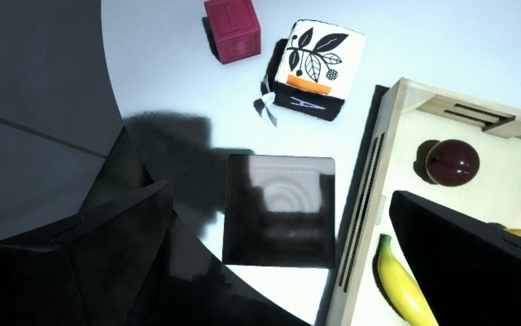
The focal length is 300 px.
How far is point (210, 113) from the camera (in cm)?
37.4
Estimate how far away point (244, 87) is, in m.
0.38
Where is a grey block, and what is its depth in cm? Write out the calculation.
Location: (301, 217)
Endpoints: (278, 267), (283, 155)
Apparent size = √((283 − 278)² + (267 − 155)²) = 112 px
Actual size ≈ 5.3 cm
Depth = focal length × actual size ÷ apparent size = 300 × 5.3 ÷ 112 = 14.2 cm
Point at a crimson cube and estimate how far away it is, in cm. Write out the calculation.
Location: (227, 33)
Endpoints: (212, 33), (257, 20)
Apparent size = √((257 − 212)² + (33 − 20)²) = 47 px
Actual size ≈ 5.3 cm
Depth = focal length × actual size ÷ apparent size = 300 × 5.3 ÷ 47 = 33.8 cm
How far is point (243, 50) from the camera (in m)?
0.37
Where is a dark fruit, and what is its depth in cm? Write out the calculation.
Location: (459, 161)
Endpoints: (453, 139), (453, 187)
Apparent size = 187 − 139 = 48 px
Actual size ≈ 5.1 cm
Depth = focal length × actual size ÷ apparent size = 300 × 5.1 ÷ 48 = 31.9 cm
